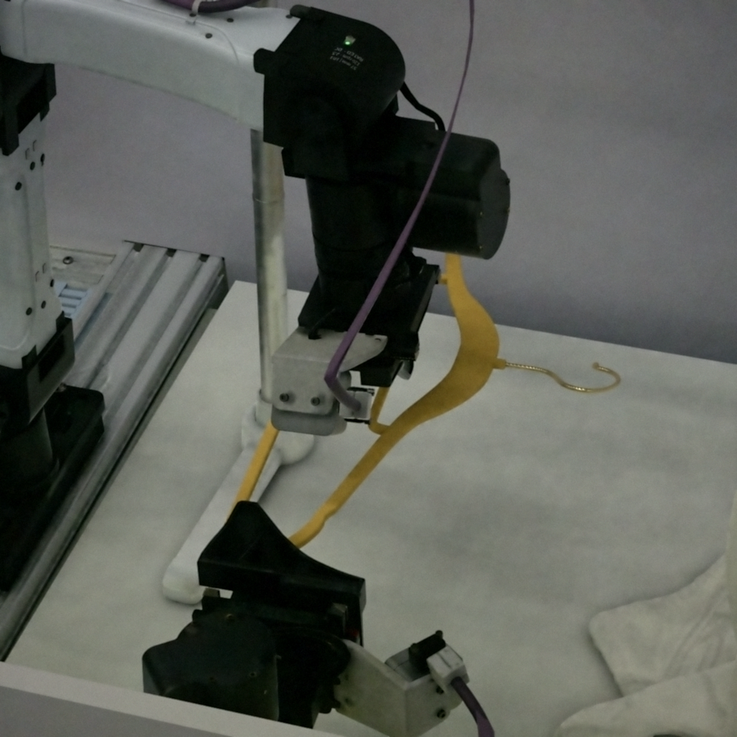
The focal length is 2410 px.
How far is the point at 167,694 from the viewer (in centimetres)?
128.7

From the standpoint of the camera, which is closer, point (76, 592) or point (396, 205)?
point (396, 205)

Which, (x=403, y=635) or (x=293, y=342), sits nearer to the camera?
(x=293, y=342)

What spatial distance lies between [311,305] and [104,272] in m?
0.54

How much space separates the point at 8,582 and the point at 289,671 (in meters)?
0.41

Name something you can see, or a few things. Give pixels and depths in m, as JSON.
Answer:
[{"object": "yellow hanger", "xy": [476, 342], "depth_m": 1.626}]

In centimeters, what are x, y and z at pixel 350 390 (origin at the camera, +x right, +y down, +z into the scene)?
(-1.1, 1.3, 146.8)

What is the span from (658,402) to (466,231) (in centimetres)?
46.7

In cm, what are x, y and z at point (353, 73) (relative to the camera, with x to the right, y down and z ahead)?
(-0.9, -17.3, 141.0)

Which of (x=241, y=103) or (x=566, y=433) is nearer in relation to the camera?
(x=241, y=103)

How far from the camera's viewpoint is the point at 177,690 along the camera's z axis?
4.226 ft

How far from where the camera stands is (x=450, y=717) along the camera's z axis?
63.99 inches

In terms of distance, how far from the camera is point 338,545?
1758mm

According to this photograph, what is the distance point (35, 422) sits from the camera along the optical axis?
1746 mm

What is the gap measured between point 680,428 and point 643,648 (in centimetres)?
23.9

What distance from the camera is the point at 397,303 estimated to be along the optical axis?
1517 millimetres

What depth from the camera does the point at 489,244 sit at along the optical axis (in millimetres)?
1455

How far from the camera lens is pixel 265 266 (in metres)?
1.72
